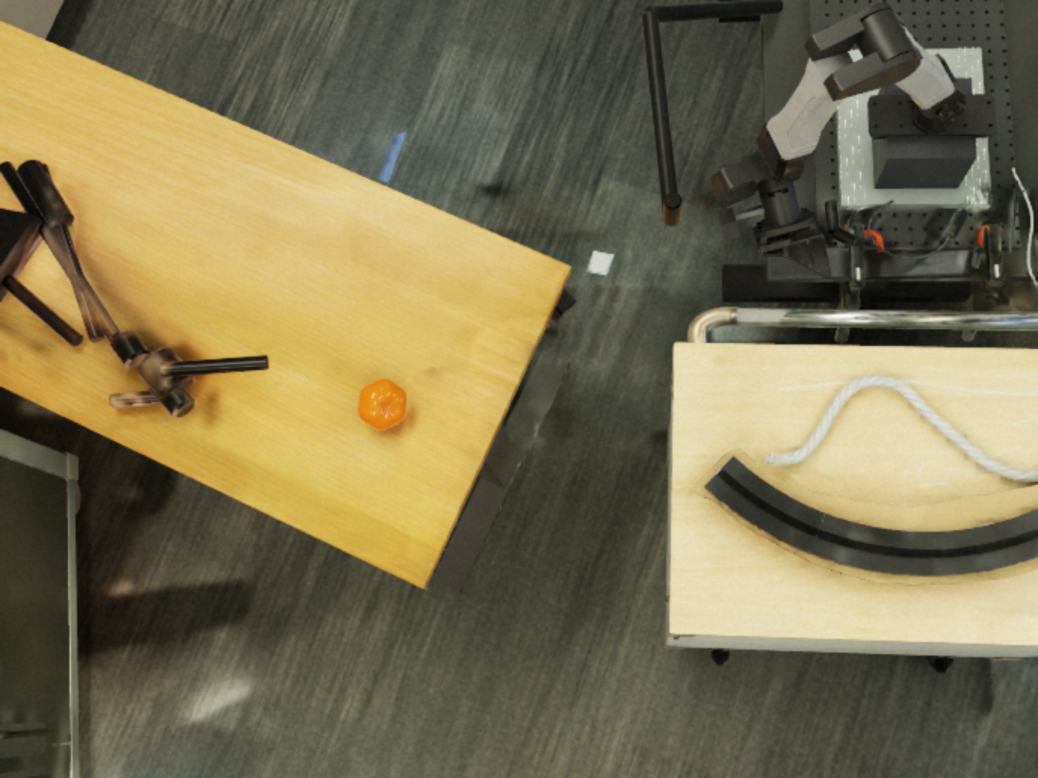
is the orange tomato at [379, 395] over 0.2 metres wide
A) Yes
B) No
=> B)
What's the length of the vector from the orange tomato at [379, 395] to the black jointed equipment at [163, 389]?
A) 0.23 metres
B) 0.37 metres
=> B)
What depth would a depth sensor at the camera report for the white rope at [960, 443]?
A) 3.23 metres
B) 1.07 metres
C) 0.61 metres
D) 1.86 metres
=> D)
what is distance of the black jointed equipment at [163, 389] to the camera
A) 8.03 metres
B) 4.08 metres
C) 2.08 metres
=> C)
